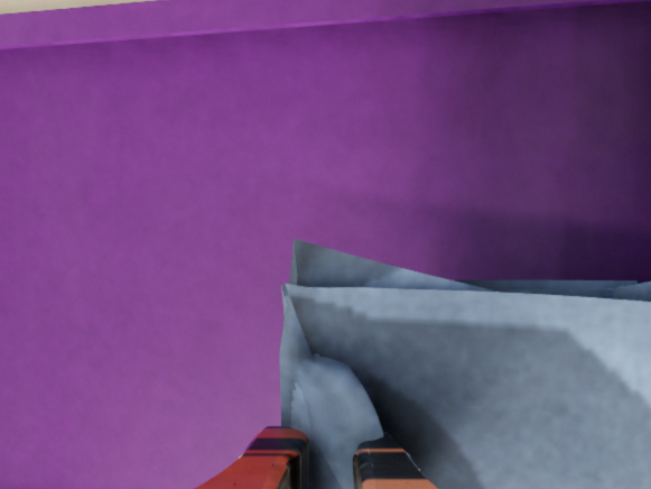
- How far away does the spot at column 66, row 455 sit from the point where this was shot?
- about 31.7 centimetres
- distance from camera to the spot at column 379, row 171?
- about 25.7 centimetres
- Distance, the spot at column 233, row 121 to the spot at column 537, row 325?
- about 12.6 centimetres
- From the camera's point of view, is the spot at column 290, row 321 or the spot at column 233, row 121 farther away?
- the spot at column 233, row 121
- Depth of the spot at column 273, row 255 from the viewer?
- about 27.4 centimetres
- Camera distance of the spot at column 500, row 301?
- about 17.5 centimetres
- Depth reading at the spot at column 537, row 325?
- about 17.4 centimetres
